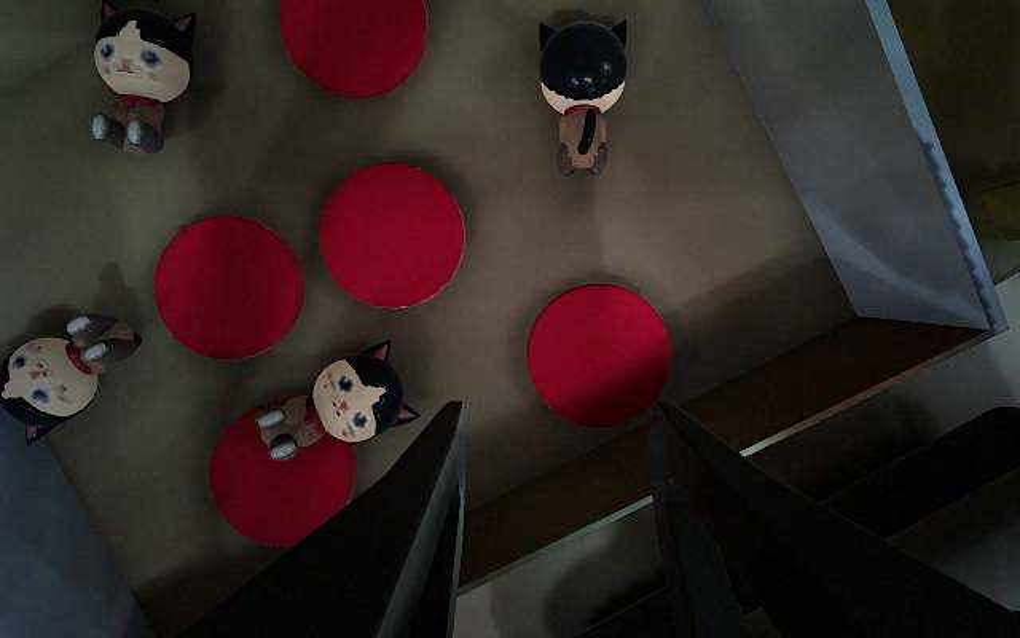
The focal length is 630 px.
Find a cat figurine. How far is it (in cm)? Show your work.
Position in the image: (574, 63)
Endpoints: (581, 21), (586, 167)
Span in the image = sqrt((586 - 581)^2 + (167 - 21)^2) = 146 px
Real span: about 4.1 cm
Distance from the camera = focal length * real span / span in the image = 630 * 4.1 / 146 = 17.7 cm
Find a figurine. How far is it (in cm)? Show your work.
Position in the image: (69, 369)
Endpoints: (50, 338), (89, 403)
Span in the image = sqrt((89 - 50)^2 + (403 - 338)^2) = 76 px
Real span: about 2.2 cm
Distance from the camera = focal length * real span / span in the image = 630 * 2.2 / 76 = 18.2 cm
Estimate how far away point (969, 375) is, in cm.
57.5
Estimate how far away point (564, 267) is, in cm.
20.2
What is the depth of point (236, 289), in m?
0.20
